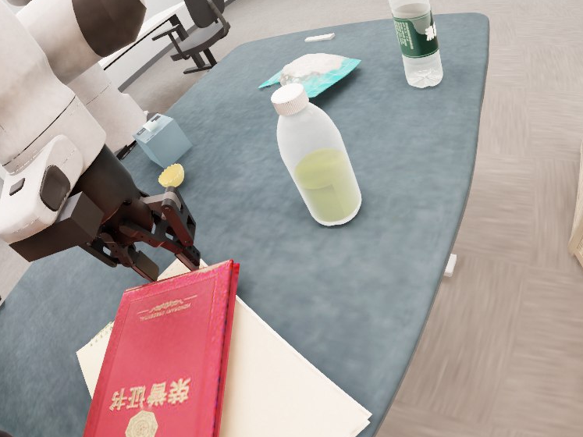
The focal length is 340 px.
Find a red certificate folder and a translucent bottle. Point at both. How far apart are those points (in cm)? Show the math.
Red certificate folder: at (143, 382), depth ≈ 26.6 cm
Translucent bottle: at (327, 157), depth ≈ 29.9 cm
Offset in the image plane ≈ 26.7 cm
Depth offset = 29.9 − 26.6 = 3.3 cm
Total distance = √(offset in the image plane² + depth offset²) = √(26.7² + 3.3²) = 26.9 cm
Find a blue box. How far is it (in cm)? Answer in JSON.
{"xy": [171, 136], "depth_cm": 60.8}
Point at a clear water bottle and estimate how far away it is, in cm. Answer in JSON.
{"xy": [401, 2], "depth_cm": 37.5}
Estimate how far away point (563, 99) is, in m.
1.118
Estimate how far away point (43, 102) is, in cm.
21.4
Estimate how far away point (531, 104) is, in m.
1.209
